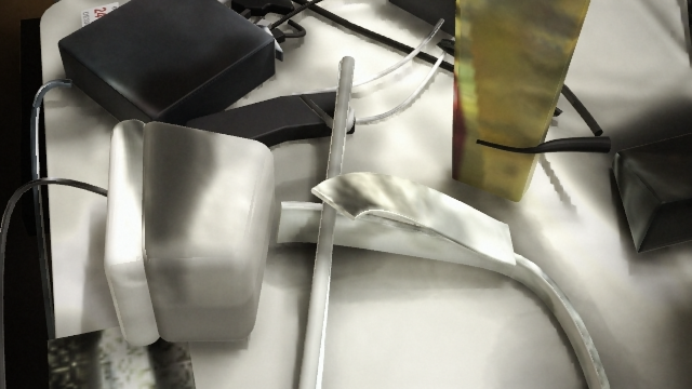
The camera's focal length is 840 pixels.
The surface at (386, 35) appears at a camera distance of sixty-seven centimetres.
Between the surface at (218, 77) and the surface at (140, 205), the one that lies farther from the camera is the surface at (218, 77).
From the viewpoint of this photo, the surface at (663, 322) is forty-nine centimetres away.
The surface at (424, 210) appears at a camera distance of forty-eight centimetres.
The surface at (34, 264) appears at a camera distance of one hundred forty centimetres.
